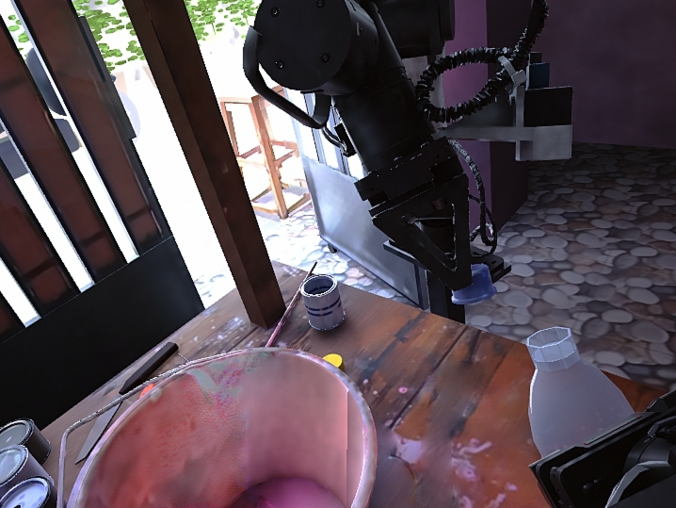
Given 2 metres, is the knife at (148, 367) nearer the camera than that?
yes
In terms of distance from the camera, by what margin does the spot at (290, 98) exceed the spot at (314, 8), in meters?
1.63 metres
Give the depth of the paint bucket at (255, 436) relative to the camera. Report lengths in meters.
0.51 metres
Checking: how far is the spot at (7, 325) from my camera right now, in meters?
1.28 metres
depth of the spot at (125, 162)
Report lengths in meters.
1.44 metres
